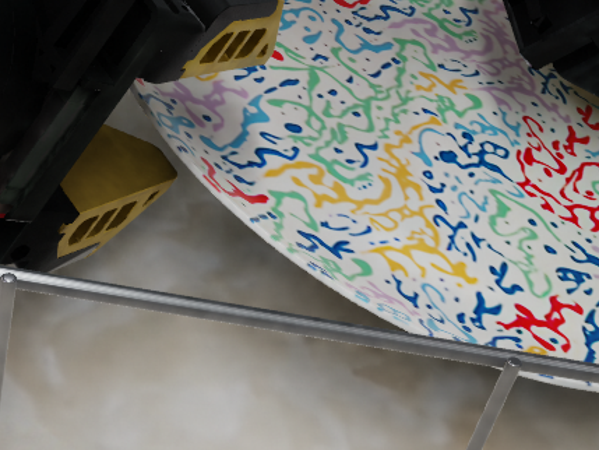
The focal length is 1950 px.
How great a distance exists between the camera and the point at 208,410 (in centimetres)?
56.3

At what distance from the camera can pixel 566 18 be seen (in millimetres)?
629

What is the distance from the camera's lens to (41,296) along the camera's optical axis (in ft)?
1.895

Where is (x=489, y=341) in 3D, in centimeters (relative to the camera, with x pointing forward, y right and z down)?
(55.6, 5.4, 3.3)

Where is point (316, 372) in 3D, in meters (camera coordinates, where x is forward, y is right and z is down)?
(0.583, 0.005, 0.044)

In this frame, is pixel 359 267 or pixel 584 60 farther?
pixel 584 60

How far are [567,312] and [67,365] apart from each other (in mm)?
152

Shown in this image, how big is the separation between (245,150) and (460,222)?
73 mm

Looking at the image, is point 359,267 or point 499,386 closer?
point 499,386

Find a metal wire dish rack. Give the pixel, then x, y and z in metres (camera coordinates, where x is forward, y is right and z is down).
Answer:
[218, 313], at (0.435, -0.018, 0.020)

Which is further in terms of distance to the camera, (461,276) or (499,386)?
(461,276)

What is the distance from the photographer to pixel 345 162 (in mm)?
597

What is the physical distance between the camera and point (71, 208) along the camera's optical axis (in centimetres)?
52.9

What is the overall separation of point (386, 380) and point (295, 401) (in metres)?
0.031

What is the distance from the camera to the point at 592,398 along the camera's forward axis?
0.604 metres

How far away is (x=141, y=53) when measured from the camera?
486 millimetres

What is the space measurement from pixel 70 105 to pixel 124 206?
0.280 ft

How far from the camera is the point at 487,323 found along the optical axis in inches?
22.31
